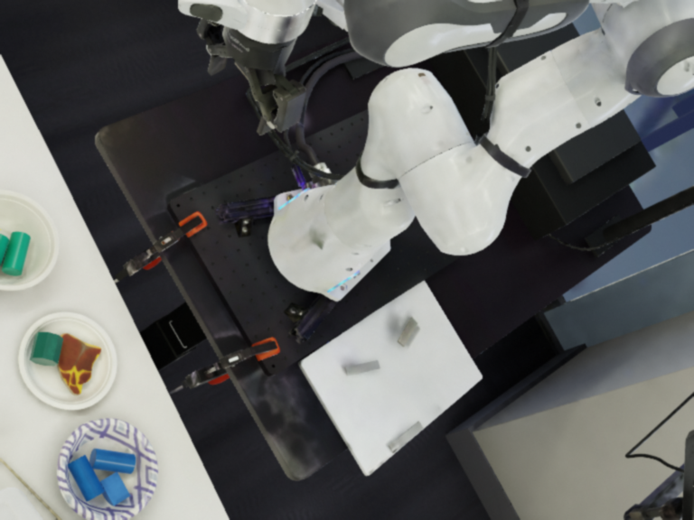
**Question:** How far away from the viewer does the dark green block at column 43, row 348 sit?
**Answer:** It's about 1.55 m away.

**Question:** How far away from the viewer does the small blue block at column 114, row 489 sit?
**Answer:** It's about 1.56 m away.

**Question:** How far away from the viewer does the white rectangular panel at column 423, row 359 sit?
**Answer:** It's about 1.76 m away.

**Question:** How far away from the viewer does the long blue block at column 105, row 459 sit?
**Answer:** It's about 1.55 m away.

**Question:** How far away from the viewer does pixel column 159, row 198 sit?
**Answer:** It's about 1.61 m away.

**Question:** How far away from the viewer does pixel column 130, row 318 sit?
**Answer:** It's about 1.68 m away.

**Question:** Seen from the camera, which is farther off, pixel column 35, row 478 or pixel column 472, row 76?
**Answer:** It would be pixel column 472, row 76.

